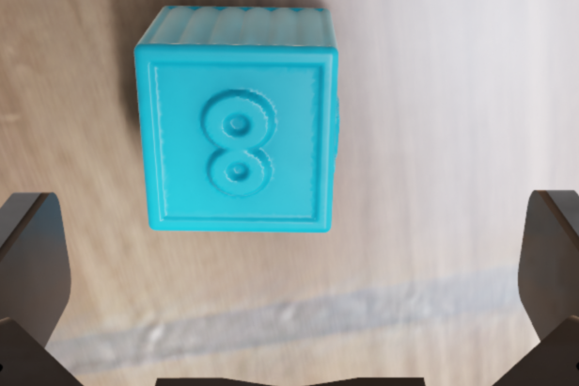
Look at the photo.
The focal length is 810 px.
Which way and how far, on each of its three axes, should the hand travel to reach point column 122, row 2? I need it in m. Use a full sentence.
Answer: In gripper coordinates, the offset from the fingertips to point column 122, row 2 is 0.056 m to the left, 0.020 m up and 0.129 m forward.
Which way and how far, on each of its three axes, should the hand travel to reach point column 50, row 57? I need it in m. Use a full sentence.
Answer: In gripper coordinates, the offset from the fingertips to point column 50, row 57 is 0.082 m to the left, 0.002 m up and 0.130 m forward.
Whether the teal cube at pixel column 232, row 125 is to the gripper's right.
Answer: nope
